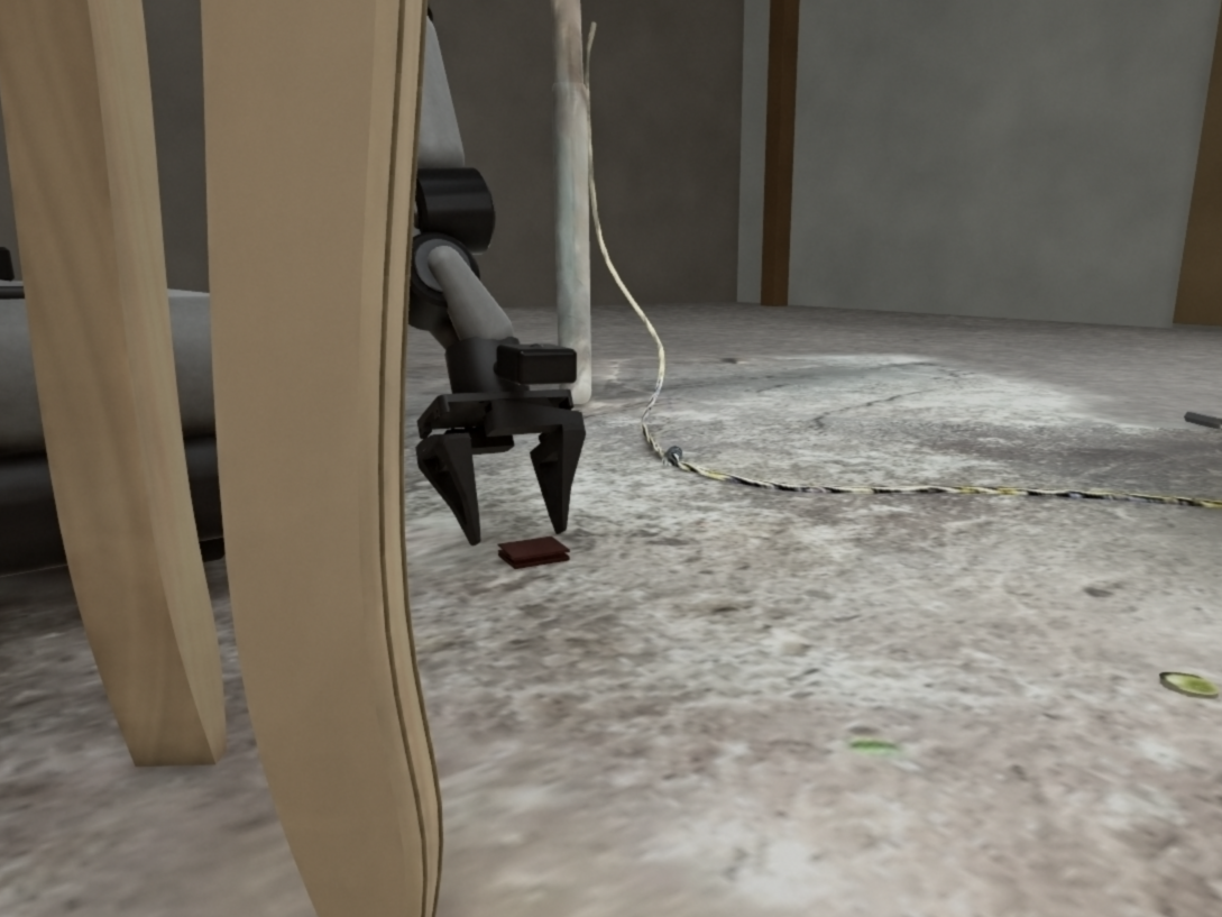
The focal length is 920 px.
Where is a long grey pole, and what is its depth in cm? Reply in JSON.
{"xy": [570, 306], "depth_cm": 135.1}
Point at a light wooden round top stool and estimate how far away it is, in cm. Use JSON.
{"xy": [330, 143], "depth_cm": 21.8}
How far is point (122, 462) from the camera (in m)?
0.35
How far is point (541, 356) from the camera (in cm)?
59.2
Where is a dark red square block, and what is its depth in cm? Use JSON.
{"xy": [552, 550], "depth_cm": 68.3}
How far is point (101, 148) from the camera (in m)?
0.34
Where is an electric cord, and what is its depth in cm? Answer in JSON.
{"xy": [669, 459], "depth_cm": 101.3}
